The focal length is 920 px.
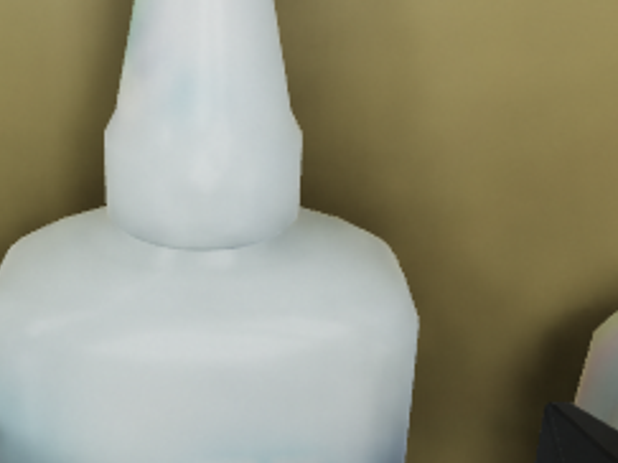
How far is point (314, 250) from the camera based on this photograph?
0.12m

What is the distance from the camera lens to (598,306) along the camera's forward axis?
0.505 feet

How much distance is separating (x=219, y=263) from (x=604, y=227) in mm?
68

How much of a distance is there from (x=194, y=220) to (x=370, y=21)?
0.139 ft

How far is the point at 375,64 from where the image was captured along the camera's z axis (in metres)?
0.13

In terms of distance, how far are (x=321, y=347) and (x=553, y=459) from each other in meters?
0.03

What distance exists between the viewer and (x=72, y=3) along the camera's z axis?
12.3 centimetres

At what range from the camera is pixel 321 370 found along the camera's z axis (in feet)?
0.37

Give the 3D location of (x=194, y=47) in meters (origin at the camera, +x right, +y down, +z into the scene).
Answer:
(-0.013, -0.021, 0.102)

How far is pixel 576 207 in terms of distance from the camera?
5.74 inches

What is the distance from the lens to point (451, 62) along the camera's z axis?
0.13m

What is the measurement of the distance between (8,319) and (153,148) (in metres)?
0.03

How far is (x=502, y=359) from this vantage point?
0.16 m

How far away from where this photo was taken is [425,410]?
15.9 cm

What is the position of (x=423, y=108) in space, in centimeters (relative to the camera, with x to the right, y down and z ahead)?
(1.7, -1.8, 13.6)

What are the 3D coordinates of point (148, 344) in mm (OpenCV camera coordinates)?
(-19, 13, 109)
